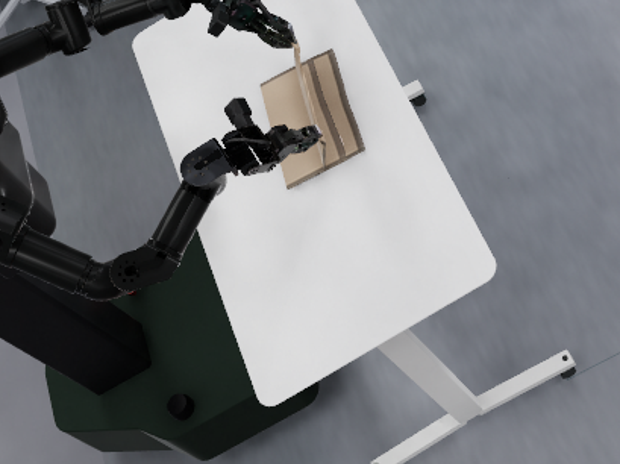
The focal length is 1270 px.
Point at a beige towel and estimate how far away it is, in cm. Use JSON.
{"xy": [293, 96], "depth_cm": 311.6}
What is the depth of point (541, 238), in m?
3.561
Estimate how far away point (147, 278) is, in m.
2.547
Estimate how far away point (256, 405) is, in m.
3.318
